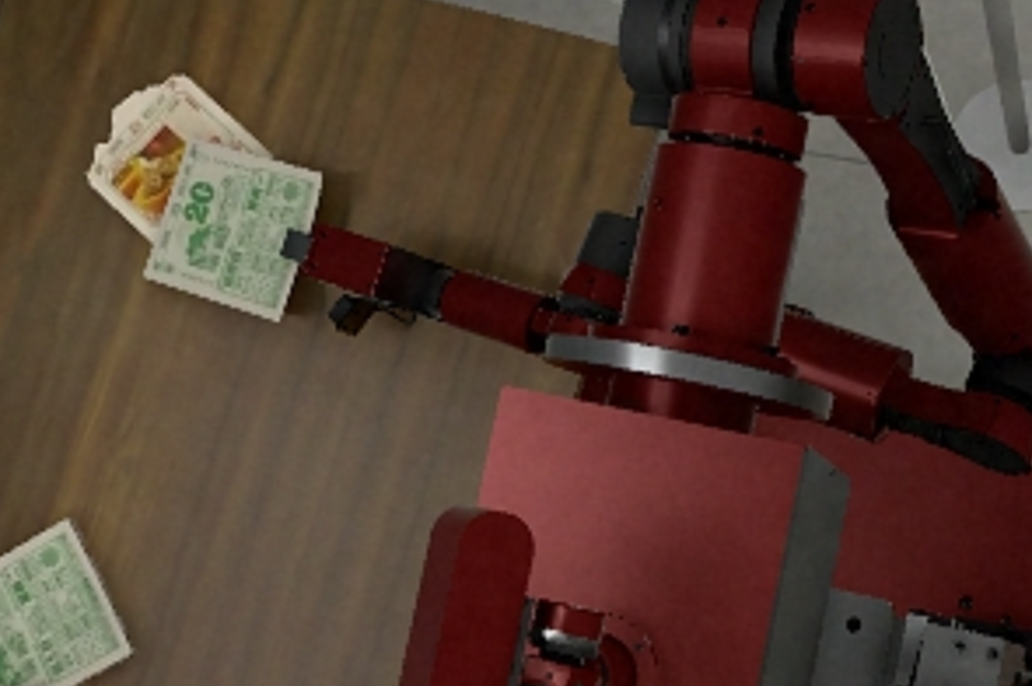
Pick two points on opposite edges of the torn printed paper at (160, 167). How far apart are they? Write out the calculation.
True span ≈ 12.4 cm
Edge pixels: (118, 210), (220, 108)
Span in the image = √((220 - 118)² + (210 - 108)²) = 144 px
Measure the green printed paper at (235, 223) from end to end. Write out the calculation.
True span ≈ 12.6 cm
Edge pixels: (210, 300), (258, 157)
Span in the image = √((258 - 210)² + (300 - 157)²) = 151 px
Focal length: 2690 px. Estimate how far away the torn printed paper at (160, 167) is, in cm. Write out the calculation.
Depth = focal length × true span / span in the image = 2690 × 12.4 / 144 = 231.6 cm
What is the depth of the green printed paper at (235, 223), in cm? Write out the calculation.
Depth = focal length × true span / span in the image = 2690 × 12.6 / 151 = 224.5 cm
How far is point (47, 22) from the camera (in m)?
2.37
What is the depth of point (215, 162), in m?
2.28
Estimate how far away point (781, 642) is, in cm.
155.6
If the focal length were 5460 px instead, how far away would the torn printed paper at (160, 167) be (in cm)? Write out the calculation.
Depth = focal length × true span / span in the image = 5460 × 12.4 / 144 = 470.2 cm
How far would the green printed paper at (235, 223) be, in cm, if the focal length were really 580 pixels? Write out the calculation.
Depth = focal length × true span / span in the image = 580 × 12.6 / 151 = 48.4 cm
